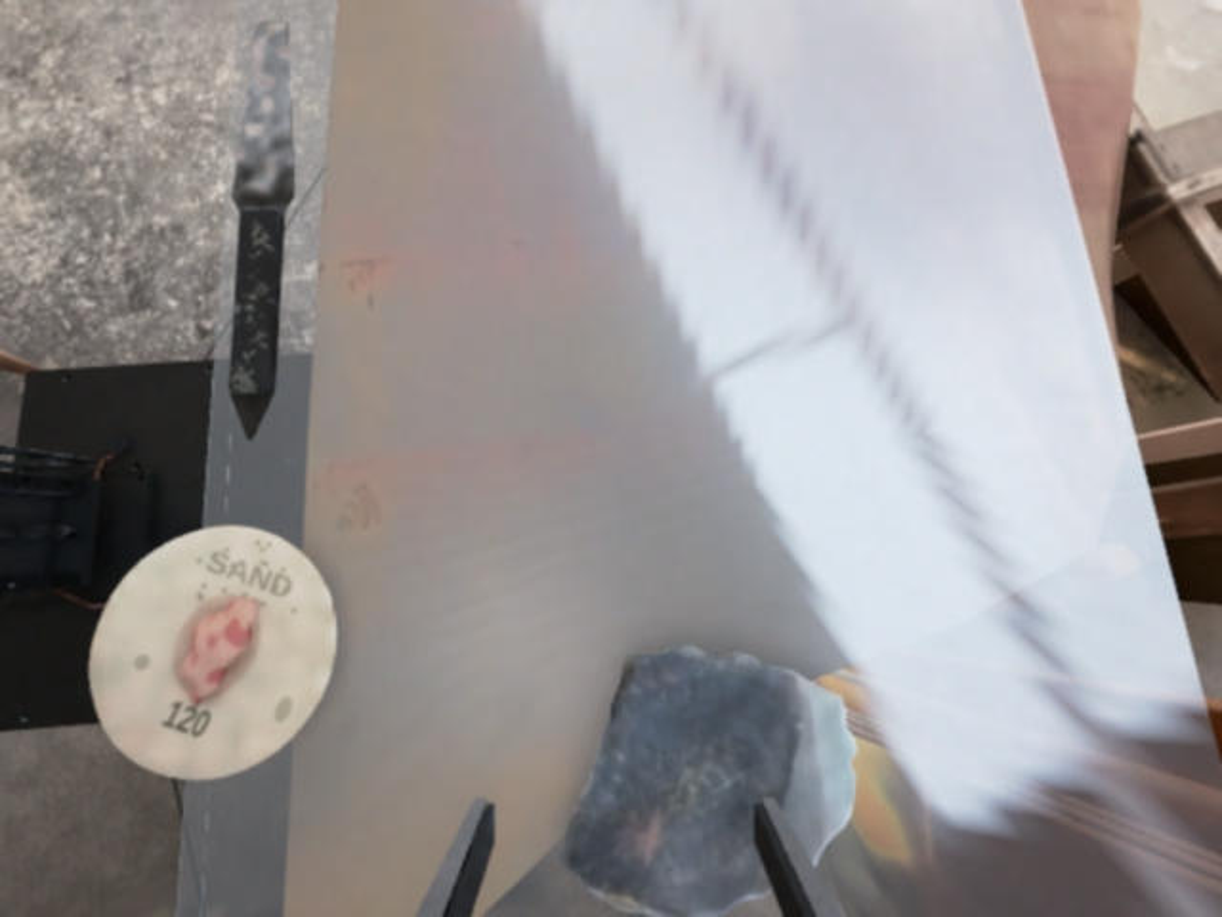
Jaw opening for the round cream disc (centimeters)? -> 9.3
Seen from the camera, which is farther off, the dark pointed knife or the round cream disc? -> dark pointed knife
